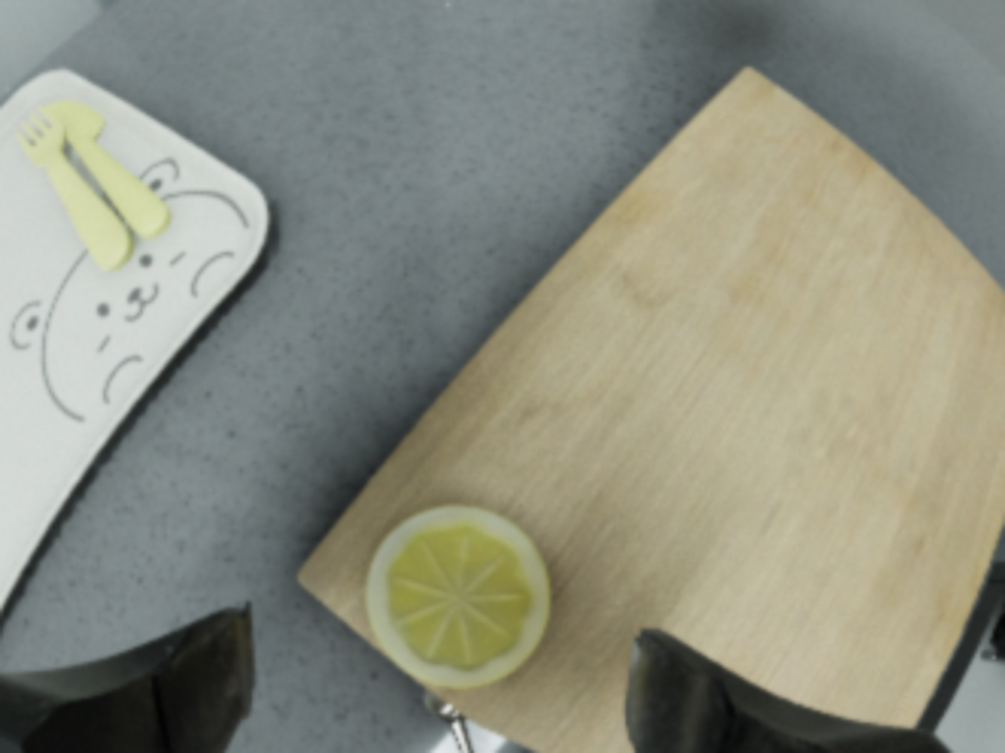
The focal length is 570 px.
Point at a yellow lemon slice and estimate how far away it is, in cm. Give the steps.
Location: (453, 566)
Endpoints: (456, 504), (456, 689)
Size in the image = 689 - 504 = 185 px
Real size ≈ 5.8 cm
Distance = focal length * real size / size in the image = 570 * 5.8 / 185 = 17.9 cm
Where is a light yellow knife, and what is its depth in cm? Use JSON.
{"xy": [132, 195], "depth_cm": 20.4}
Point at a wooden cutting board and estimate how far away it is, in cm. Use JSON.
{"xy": [797, 365], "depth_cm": 19.7}
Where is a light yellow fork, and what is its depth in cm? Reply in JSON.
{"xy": [98, 223], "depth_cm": 19.8}
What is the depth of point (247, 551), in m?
0.190
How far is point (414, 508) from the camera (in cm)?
17.9
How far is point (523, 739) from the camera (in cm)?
16.8
